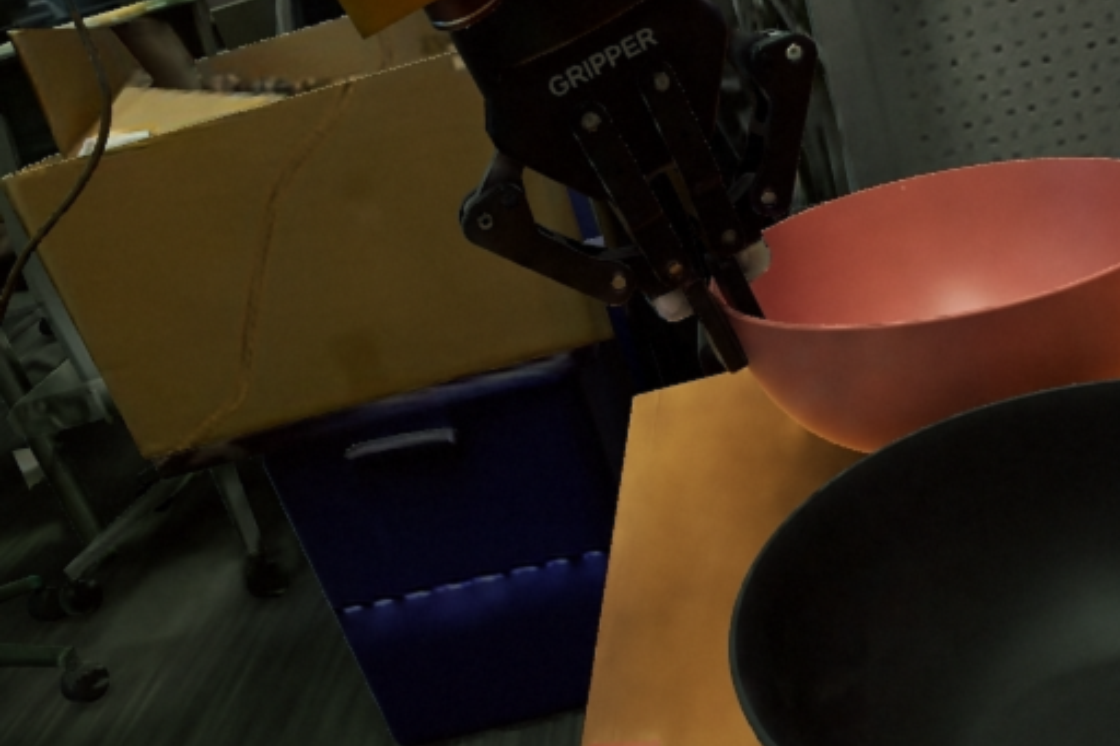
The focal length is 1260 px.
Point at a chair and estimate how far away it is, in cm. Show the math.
Pixel: (73, 688)
Edges: (8, 643), (104, 691)
Span in the image = √((104 - 8)² + (691 - 643)²) = 107 px
Real span ≈ 16.4 cm
Depth = focal length · real span / span in the image = 1260 · 16.4 / 107 = 193.1 cm
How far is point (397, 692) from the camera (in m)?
1.579
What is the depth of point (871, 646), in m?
0.336
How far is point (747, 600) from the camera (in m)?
0.301
